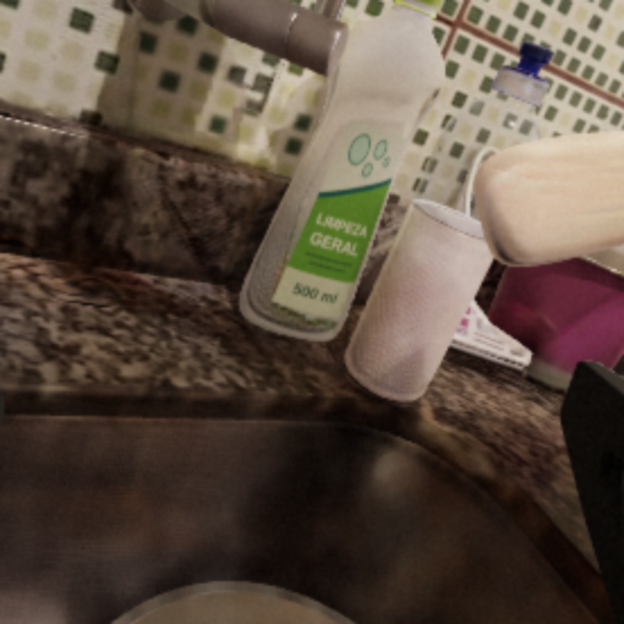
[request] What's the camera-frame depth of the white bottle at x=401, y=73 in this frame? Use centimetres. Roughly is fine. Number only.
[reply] 34
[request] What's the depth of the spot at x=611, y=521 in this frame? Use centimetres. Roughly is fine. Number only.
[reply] 10
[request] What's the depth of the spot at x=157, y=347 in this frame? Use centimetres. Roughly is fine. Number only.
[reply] 35
